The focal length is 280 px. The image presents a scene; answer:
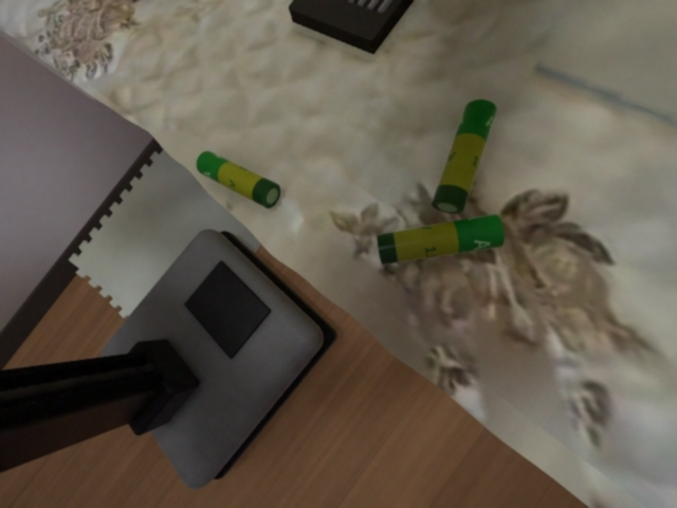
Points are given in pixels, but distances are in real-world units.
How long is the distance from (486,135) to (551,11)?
0.082 metres

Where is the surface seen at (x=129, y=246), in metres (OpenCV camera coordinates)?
(-0.775, -0.029, 1.029)

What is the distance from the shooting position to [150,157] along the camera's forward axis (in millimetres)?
1049

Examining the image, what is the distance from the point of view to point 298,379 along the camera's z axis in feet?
2.320

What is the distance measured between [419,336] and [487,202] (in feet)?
0.220

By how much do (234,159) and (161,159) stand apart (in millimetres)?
1116

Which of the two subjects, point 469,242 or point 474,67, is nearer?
point 469,242

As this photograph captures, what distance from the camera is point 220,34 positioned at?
0.625ft

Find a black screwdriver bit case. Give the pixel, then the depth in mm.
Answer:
(373, 24), 150 mm

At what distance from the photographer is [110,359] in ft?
1.788

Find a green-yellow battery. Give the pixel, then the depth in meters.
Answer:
(232, 175), 0.145 meters

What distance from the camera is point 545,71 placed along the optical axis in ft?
0.432

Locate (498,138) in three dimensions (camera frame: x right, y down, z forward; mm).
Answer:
(75, -54, 130)

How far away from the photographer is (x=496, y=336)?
0.371ft

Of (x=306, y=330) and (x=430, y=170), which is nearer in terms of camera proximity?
(x=430, y=170)

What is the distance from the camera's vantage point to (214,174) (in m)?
0.150

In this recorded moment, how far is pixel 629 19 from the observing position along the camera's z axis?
5.02 inches

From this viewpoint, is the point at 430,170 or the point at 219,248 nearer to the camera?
the point at 430,170

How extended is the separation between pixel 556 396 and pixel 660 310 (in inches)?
1.93
